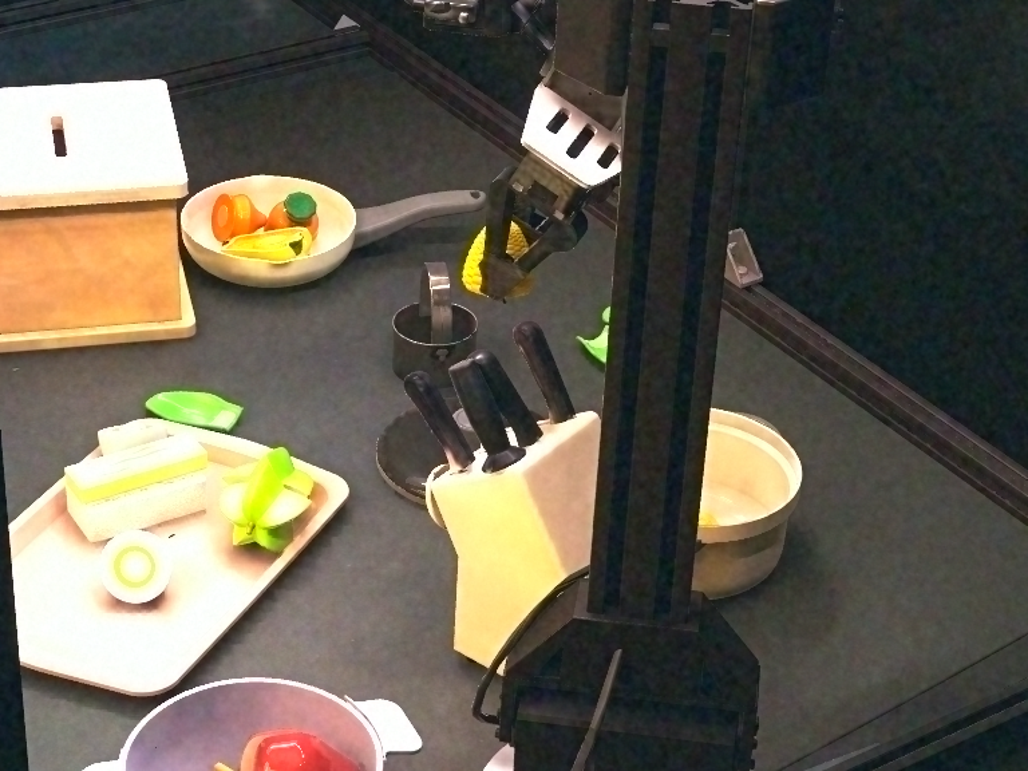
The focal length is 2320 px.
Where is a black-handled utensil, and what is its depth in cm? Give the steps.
Position in the image: (466, 375)
Edges: (455, 364), (507, 467)
Size in the image = √((507 − 455)² + (467 − 364)²) = 115 px
Actual size ≈ 5.7 cm
Distance = focal length × actual size / size in the image = 2320 × 5.7 / 115 = 115.0 cm
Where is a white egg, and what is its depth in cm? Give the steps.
Position in the image: (139, 573)
Edges: (99, 566), (172, 566)
Size in the image = 172 − 99 = 73 px
Actual size ≈ 3.9 cm
Distance = focal length × actual size / size in the image = 2320 × 3.9 / 73 = 123.9 cm
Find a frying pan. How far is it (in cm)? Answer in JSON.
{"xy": [341, 234], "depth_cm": 157.2}
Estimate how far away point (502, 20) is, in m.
1.171
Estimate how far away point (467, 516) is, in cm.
116.2
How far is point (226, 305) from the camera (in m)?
1.506
